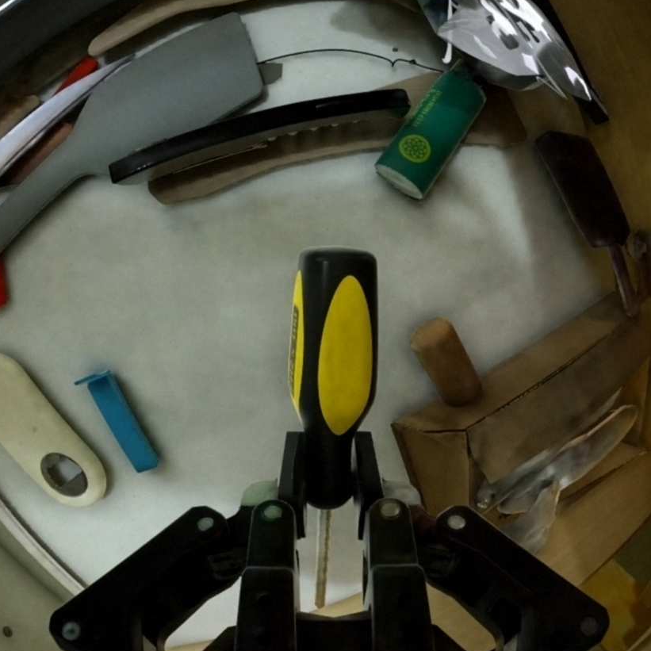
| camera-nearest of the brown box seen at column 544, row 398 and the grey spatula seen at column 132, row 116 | the grey spatula |
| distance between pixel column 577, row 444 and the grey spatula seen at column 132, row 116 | 12.2 inches |
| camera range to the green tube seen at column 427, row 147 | 5.3 inches |
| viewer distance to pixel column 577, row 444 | 7.2 inches |
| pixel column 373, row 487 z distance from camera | 3.9 inches |
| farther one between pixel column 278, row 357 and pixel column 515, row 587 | pixel column 278, row 357 |
